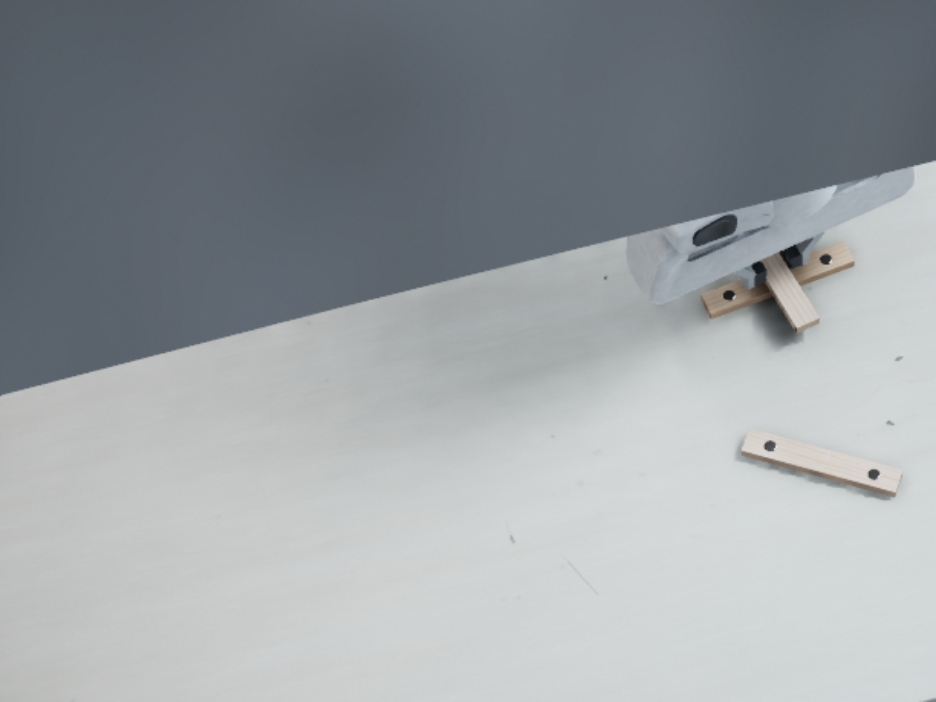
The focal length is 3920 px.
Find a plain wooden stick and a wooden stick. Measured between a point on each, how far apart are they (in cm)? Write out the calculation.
Plain wooden stick: at (780, 276), depth ≈ 264.4 cm
Wooden stick: at (797, 459), depth ≈ 258.2 cm
Offset across the image ≈ 12.1 cm
Depth offset = 264.4 − 258.2 = 6.2 cm
Distance = √(offset across the image² + depth offset²) = √(12.1² + 6.2²) = 13.6 cm
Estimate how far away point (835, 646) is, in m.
2.52
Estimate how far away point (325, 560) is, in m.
2.57
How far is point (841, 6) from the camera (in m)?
1.64
